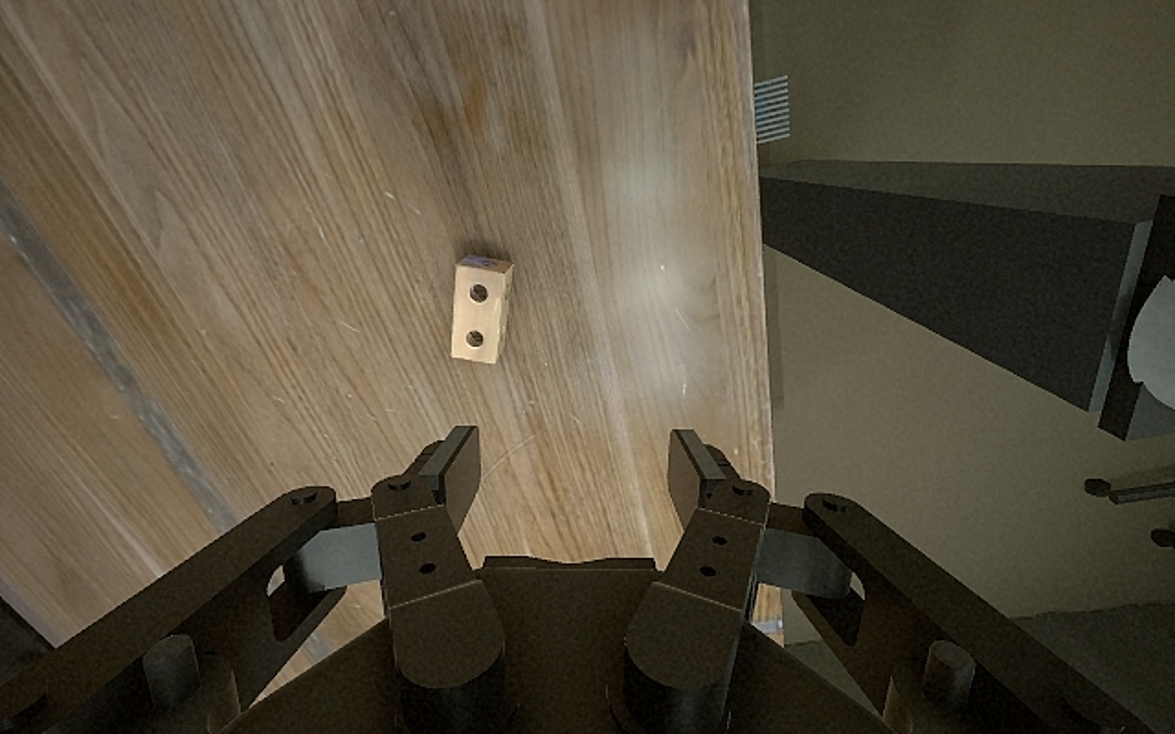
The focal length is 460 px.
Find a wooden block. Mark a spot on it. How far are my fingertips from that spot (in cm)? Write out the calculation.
Where the fingertips would meet: at (574, 457), depth ≈ 15.0 cm
Wooden block: at (487, 331), depth ≈ 29.2 cm
Ahead = object depth - fingertip depth = 29.2 - 15.0 = 14.2 cm
Right of the fingertips ≈ -5.9 cm
Down from the fingertips ≈ -5.2 cm
Distance = sqrt(ahead^2 + right^2 + down^2) = sqrt(14.2^2 + (-5.9)^2 + (-5.2)^2) = 16.2 cm
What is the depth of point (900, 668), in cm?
6.9
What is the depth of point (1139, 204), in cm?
31.8
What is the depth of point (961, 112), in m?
1.022
